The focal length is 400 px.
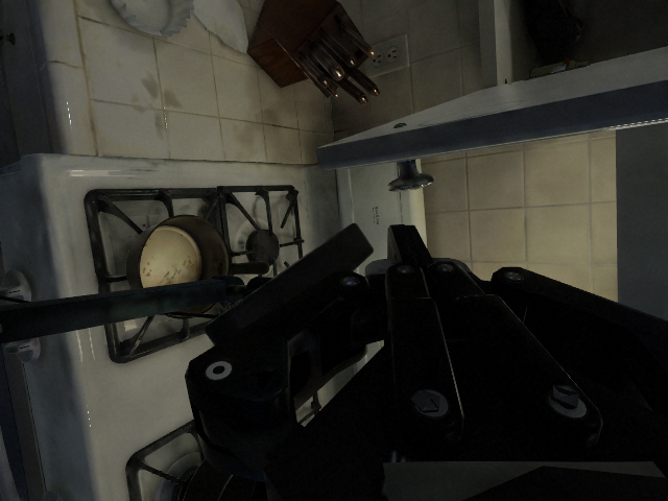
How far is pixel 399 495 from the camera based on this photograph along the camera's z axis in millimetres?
61

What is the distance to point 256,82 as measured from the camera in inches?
32.07

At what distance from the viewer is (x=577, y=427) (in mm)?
67

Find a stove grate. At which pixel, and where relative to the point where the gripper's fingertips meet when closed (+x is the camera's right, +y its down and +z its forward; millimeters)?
(260, 190), offset (-182, -122, 658)

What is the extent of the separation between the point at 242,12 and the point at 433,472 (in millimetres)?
899

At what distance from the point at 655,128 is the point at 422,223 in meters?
0.56

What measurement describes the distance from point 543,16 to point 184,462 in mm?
966

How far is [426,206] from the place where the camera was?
0.91 m

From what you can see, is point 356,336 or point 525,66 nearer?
point 356,336

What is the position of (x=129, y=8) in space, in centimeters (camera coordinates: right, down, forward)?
(-31.2, -36.9, 60.9)

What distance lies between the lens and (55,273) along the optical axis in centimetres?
53.2

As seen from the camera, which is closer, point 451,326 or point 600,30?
point 451,326

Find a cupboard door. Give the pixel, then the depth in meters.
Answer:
[630, 86], 0.159 meters

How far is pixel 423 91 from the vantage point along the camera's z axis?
870mm

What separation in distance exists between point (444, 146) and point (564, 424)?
0.16 meters

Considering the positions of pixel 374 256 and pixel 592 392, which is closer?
pixel 592 392

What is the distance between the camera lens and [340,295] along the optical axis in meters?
0.11

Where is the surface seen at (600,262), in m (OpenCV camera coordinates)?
(0.484, 0.022, 0.723)

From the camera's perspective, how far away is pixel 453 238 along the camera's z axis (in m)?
0.88

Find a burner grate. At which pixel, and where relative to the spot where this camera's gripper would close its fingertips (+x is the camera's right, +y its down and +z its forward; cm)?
[132,472], offset (-33.6, 34.0, 43.6)
